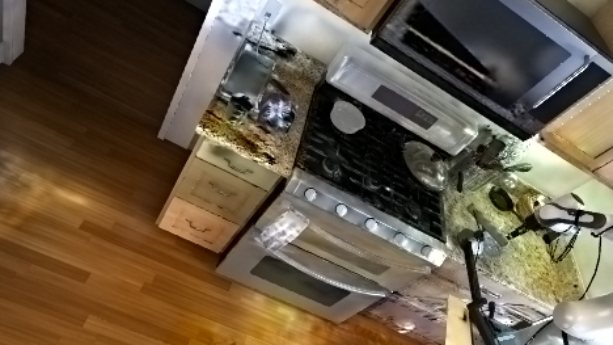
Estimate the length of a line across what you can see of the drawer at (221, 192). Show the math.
Physical size ≈ 33.2 cm
Edge pixels: (184, 174), (253, 209)
Apparent size = √((253 − 184)² + (209 − 174)²) = 77 px
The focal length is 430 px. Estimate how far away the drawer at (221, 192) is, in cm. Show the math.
Distance from the camera = focal length × physical size ÷ apparent size = 430 × 33.2 ÷ 77 = 185.4 cm
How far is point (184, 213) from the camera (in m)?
2.016
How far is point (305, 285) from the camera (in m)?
2.139
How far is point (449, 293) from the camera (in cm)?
211.3
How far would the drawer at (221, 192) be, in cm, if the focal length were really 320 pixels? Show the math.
Distance from the camera = focal length × physical size ÷ apparent size = 320 × 33.2 ÷ 77 = 138.0 cm
